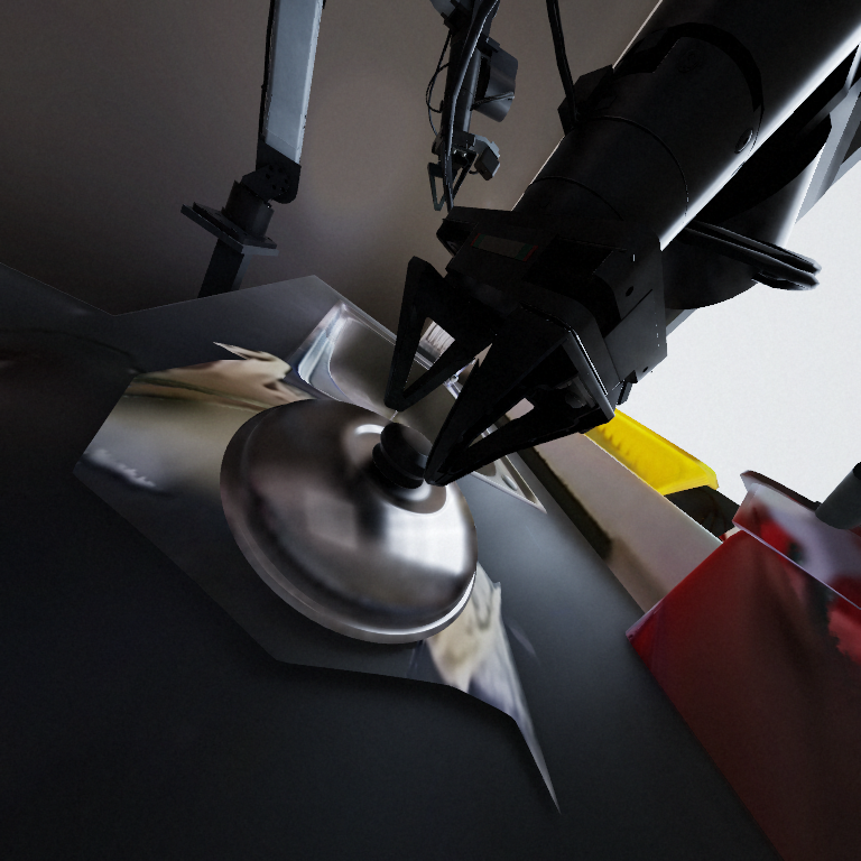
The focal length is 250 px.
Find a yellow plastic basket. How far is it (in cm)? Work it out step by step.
Location: (665, 475)
Endpoints: (640, 478), (666, 439)
Apparent size = √((666 - 640)² + (478 - 439)²) = 47 px
True size ≈ 7.3 cm
Depth = focal length · true size / apparent size = 250 · 7.3 / 47 = 38.8 cm
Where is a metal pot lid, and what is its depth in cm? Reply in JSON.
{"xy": [397, 568], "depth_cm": 10.3}
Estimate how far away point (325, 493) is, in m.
0.104
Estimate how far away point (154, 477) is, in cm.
9.2
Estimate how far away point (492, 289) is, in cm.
8.5
